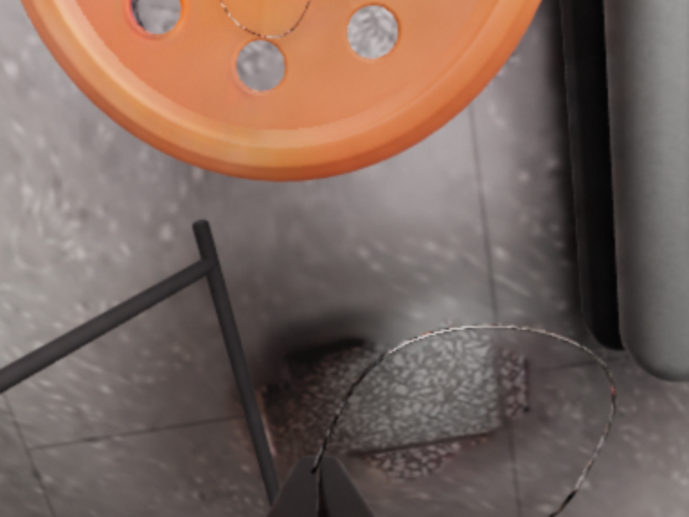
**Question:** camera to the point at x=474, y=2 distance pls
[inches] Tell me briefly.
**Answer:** Measured from the camera, the point at x=474, y=2 is 12.6 in away.

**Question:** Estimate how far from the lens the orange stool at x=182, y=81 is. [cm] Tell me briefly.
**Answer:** From the viewpoint of this photo, the orange stool at x=182, y=81 is 32.9 cm away.

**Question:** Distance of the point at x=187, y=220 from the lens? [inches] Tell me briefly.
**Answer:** The point at x=187, y=220 lies at roughly 27.5 in from the camera.

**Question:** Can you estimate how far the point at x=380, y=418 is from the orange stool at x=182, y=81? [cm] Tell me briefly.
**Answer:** distance from the orange stool at x=182, y=81 to the point at x=380, y=418 is roughly 56.4 cm

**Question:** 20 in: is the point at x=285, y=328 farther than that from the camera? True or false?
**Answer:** True

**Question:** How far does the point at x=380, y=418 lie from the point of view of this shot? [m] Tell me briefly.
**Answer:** The point at x=380, y=418 is at a depth of 0.796 m.

